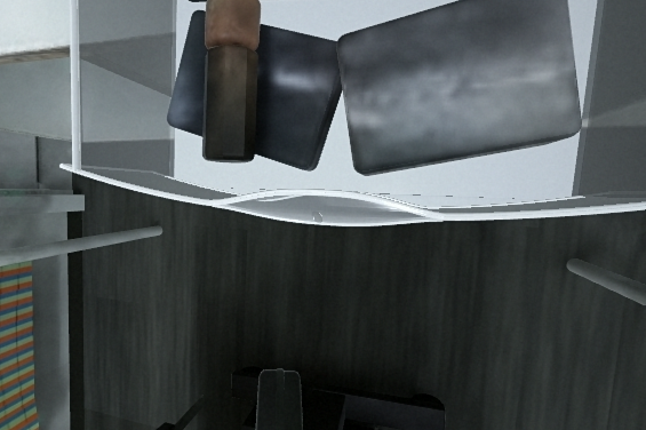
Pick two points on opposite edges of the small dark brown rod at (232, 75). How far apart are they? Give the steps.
Actual size ~ 1.5 cm
Edges: (204, 75), (257, 76)
Apparent size = sqrt((257 - 204)**2 + (76 - 75)**2) = 53 px
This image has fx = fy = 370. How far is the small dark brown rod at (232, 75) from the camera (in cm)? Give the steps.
Depth = focal length * actual size / apparent size = 370 * 1.5 / 53 = 10.5 cm
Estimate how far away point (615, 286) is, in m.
0.655
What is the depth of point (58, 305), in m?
1.174
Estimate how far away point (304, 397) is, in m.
0.943
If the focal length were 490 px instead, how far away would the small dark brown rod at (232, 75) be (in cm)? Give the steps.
Depth = focal length * actual size / apparent size = 490 * 1.5 / 53 = 13.9 cm
